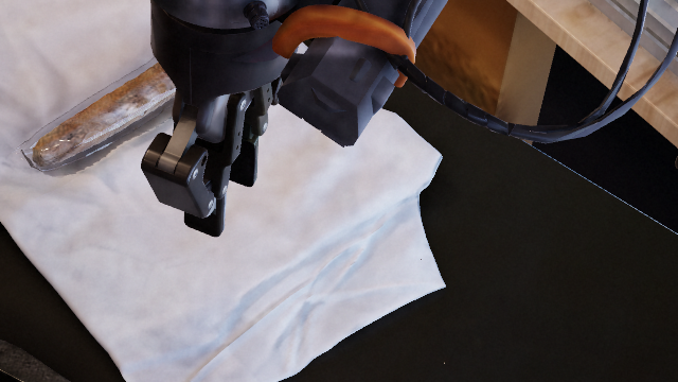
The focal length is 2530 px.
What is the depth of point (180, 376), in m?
1.545
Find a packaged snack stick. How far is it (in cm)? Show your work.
Pixel: (144, 83)
Endpoints: (80, 102), (106, 146)
Span in the image = sqrt((106 - 80)^2 + (146 - 102)^2) = 51 px
Physical span ≈ 3.3 cm
Depth = focal length * physical span / span in the image = 2530 * 3.3 / 51 = 163.7 cm
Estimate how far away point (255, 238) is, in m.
1.591
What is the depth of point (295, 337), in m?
1.568
